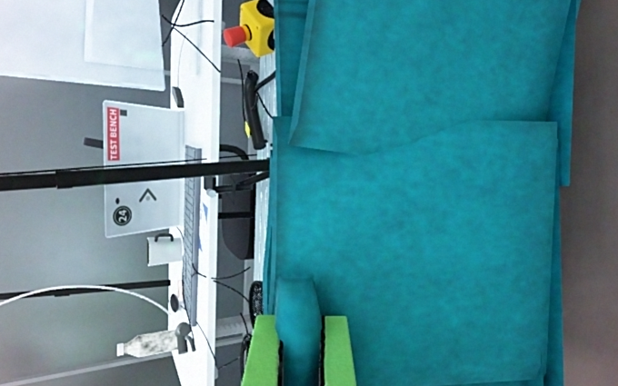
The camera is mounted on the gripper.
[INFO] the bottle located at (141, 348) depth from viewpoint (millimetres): 1098
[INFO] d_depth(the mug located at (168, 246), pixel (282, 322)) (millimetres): 1064
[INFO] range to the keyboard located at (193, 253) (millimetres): 959
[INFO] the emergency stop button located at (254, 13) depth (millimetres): 709
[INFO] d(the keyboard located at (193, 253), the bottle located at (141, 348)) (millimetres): 373
